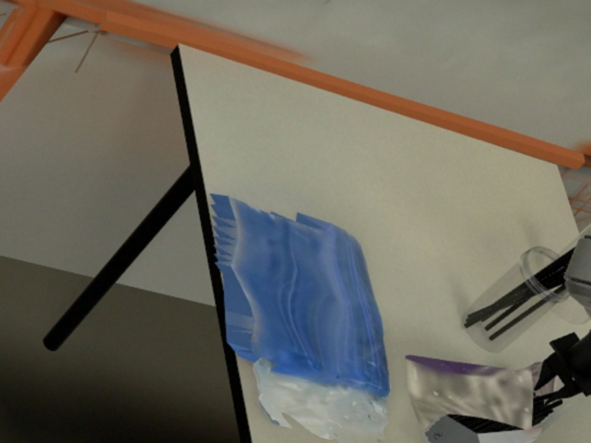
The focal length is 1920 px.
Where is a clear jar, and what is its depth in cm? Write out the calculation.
Position in the image: (518, 304)
Opposite edges: (498, 278), (538, 321)
Size in pixels = √((538 - 498)² + (321 - 278)²) = 59 px
True size ≈ 9.5 cm
Distance = focal length · true size / size in pixels = 1920 · 9.5 / 59 = 309.2 cm
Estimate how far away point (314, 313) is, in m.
2.960
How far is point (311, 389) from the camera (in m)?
2.895
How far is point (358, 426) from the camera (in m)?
2.910
